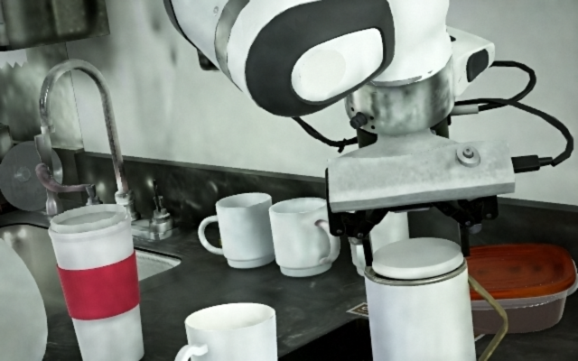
(1) How far away does the white round lid at 433,254 sit from the point where this was shot? Give it in mm.
Solution: 862mm or so.
(2) Does the spot at 191,250 fall at a range of less than 2000mm from the camera?
Solution: yes
(3) Distance of the tap spout at 48,87 relative to the spot at 68,329? Give it in mm.
Solution: Roughly 444mm in a straight line.
(4) distance from camera to the cup at 99,282? Give it in mm.
Solution: Looks like 1021mm.
